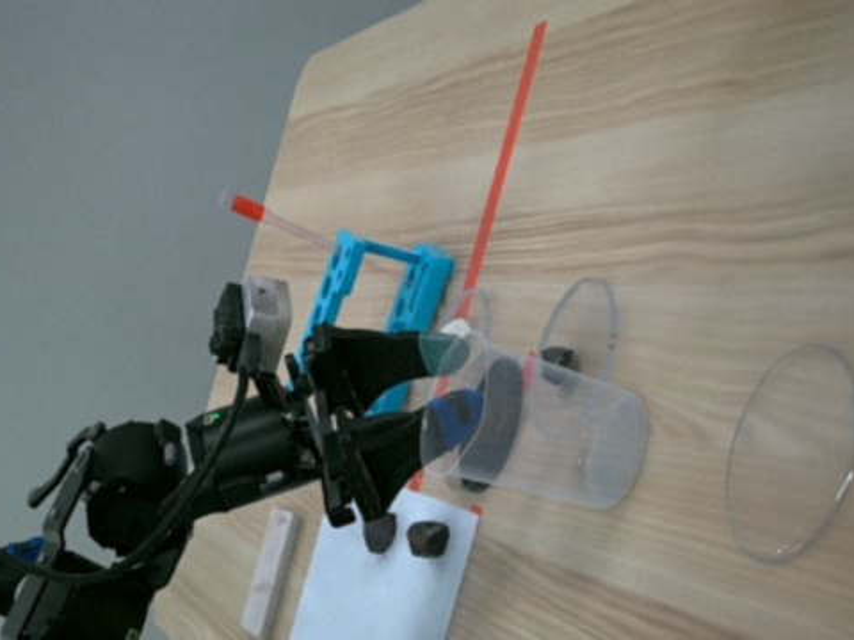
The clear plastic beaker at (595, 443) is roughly 0.064m across.
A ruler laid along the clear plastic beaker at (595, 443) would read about 0.114m.
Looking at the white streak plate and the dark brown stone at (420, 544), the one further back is the white streak plate.
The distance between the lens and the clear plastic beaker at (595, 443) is 0.845m.
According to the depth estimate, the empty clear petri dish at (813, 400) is 0.719m from the camera.
